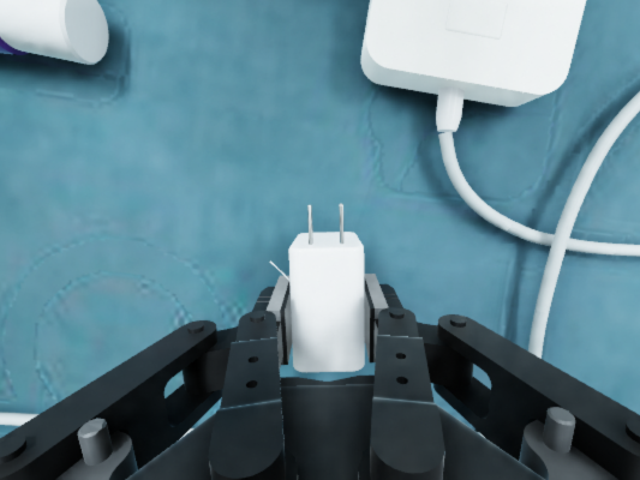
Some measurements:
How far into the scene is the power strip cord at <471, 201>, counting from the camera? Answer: roughly 173 millimeters
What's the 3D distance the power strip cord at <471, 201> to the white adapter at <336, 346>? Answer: roughly 102 millimeters
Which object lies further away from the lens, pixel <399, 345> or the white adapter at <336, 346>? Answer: the white adapter at <336, 346>
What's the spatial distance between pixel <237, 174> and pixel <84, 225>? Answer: roughly 90 millimeters
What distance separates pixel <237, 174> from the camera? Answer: roughly 188 millimeters
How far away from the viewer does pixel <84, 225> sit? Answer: roughly 194 millimeters
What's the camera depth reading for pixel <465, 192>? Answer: roughly 172 millimeters
